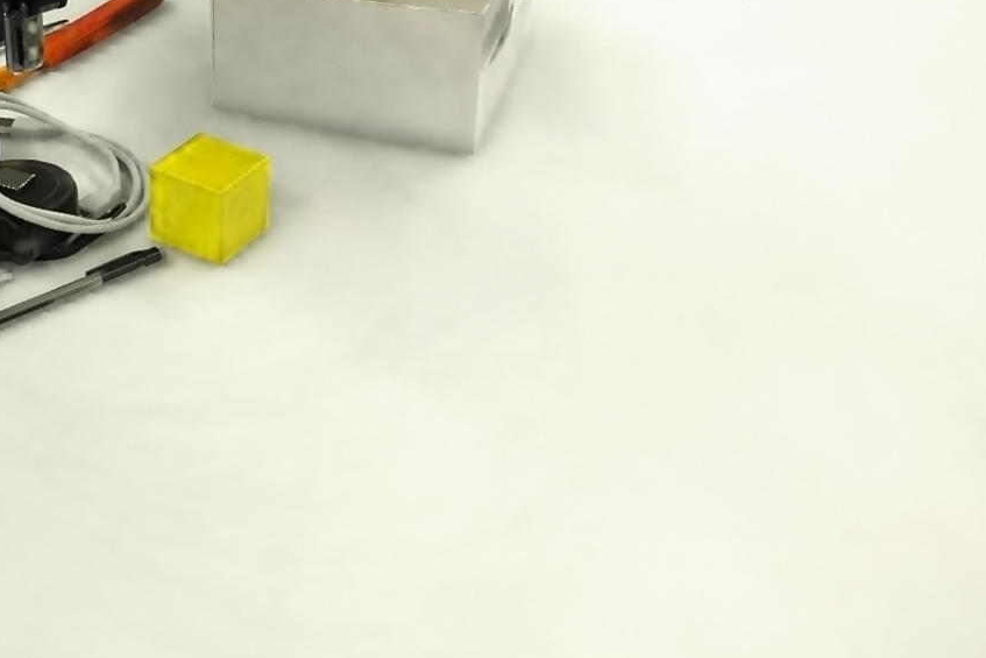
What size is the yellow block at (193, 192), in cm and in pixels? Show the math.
Real size ≈ 7.6 cm
Edges: (149, 177), (268, 219)
Size in pixels = √((268 - 149)² + (219 - 177)²) = 126 px
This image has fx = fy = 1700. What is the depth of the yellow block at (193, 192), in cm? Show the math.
Depth = focal length · real size / size in pixels = 1700 · 7.6 / 126 = 102.5 cm
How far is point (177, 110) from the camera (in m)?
1.109
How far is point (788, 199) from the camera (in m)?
1.068
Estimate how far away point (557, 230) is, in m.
1.017
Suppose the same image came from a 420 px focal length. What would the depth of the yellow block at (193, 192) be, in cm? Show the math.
Depth = focal length · real size / size in pixels = 420 · 7.6 / 126 = 25.3 cm
